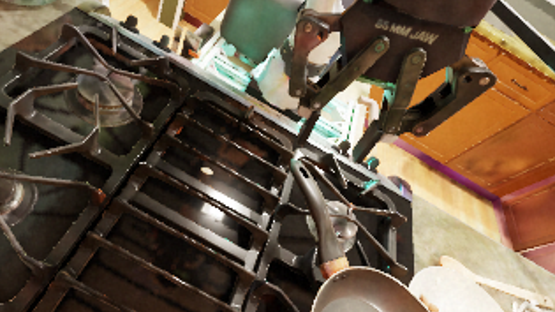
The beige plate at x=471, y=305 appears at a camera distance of 60 cm.
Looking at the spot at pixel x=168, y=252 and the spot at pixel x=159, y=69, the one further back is the spot at pixel x=159, y=69.
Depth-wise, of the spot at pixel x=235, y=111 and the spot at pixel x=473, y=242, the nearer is the spot at pixel x=235, y=111.
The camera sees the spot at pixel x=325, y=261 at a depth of 38 cm.
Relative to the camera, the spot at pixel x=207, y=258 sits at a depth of 40 cm.
